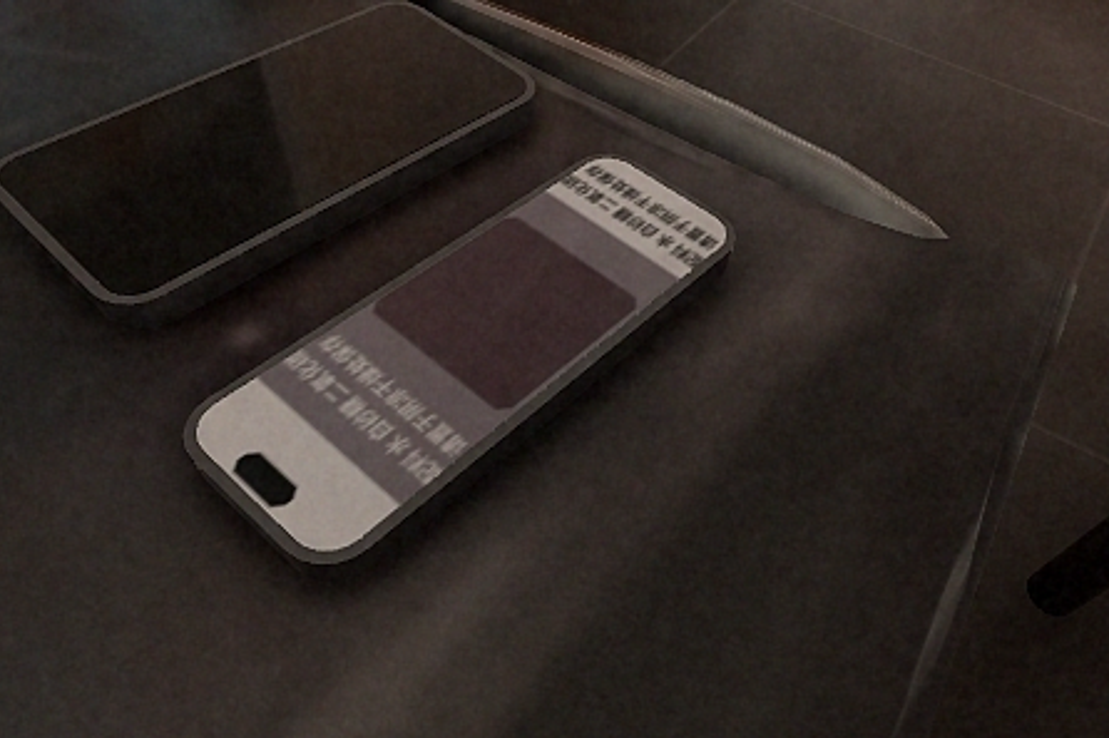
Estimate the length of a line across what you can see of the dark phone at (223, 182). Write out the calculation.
Physical span ≈ 15.2 cm
Edges: (47, 255), (511, 64)
Apparent span = √((511 - 47)² + (255 - 64)²) = 502 px
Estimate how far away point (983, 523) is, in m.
0.200
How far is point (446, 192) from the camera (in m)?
0.242
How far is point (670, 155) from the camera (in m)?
0.261
